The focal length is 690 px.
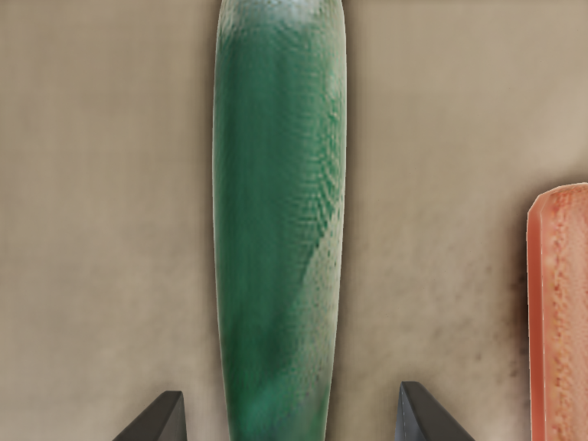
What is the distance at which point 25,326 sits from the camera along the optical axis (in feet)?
0.412

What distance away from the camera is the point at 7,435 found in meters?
0.126

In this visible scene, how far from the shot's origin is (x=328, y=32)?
0.351ft

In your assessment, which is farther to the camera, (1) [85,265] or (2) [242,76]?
(1) [85,265]

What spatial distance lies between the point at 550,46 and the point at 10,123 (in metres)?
0.098

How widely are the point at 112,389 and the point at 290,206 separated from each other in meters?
0.051

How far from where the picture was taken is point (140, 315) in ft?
0.411

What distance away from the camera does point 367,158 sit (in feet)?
0.408

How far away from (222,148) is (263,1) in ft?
0.076

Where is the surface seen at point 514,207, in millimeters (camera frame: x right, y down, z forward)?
(40, -2, 124)

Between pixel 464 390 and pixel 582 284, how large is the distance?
0.099 ft

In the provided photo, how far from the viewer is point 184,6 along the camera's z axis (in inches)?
4.90

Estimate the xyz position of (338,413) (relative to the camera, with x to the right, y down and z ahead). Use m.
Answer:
(0.008, 0.035, 0.125)

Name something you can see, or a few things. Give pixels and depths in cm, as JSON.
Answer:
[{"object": "green screwdriver", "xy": [259, 150], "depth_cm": 10.4}]

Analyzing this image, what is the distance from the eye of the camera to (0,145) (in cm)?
12.5

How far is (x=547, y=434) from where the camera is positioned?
11.1cm
